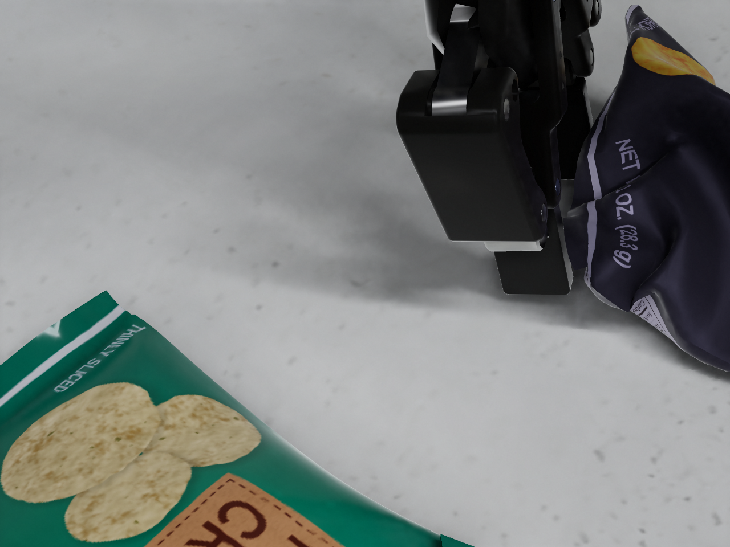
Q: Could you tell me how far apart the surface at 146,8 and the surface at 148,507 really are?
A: 11.5 inches.
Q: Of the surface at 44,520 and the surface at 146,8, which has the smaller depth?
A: The surface at 44,520.
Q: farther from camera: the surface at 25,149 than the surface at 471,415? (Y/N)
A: Y.
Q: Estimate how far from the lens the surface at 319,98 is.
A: 21.9 inches.
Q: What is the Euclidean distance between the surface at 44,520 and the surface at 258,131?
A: 8.2 inches.
